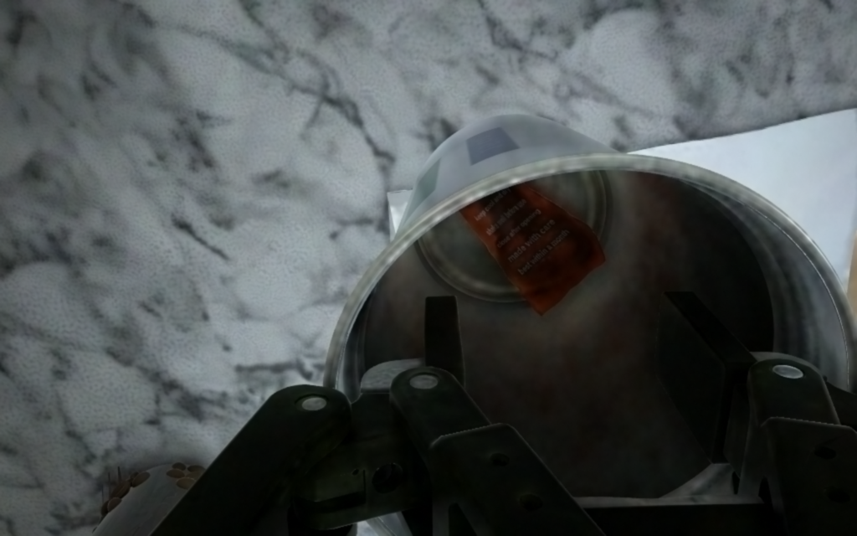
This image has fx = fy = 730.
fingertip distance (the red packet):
2.7 in
